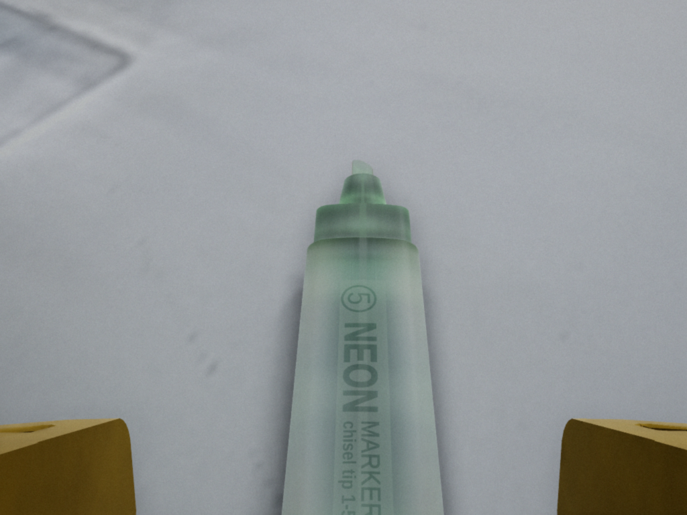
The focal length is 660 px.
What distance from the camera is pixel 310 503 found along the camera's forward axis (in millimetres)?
98

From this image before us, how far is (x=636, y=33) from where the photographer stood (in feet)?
0.709

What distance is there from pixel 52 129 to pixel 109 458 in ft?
0.475

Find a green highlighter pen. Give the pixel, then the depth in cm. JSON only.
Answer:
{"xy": [377, 350], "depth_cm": 11.6}

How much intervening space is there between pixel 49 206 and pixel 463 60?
5.08 inches

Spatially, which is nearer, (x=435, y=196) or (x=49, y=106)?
(x=435, y=196)

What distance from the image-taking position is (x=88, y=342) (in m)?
0.135

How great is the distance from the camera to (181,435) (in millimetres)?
121

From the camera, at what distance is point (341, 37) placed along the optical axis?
21.6 cm

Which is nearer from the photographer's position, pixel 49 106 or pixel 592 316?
pixel 592 316

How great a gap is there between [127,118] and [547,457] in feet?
0.465

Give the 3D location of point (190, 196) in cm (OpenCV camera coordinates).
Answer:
(-3.8, -1.5, 16.4)

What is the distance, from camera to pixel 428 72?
0.660ft

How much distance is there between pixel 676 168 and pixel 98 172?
0.150 metres

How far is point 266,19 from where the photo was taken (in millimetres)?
224

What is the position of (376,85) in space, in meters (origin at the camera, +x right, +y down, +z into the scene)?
(0.010, -0.052, 0.197)

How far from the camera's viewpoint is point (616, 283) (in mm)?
144
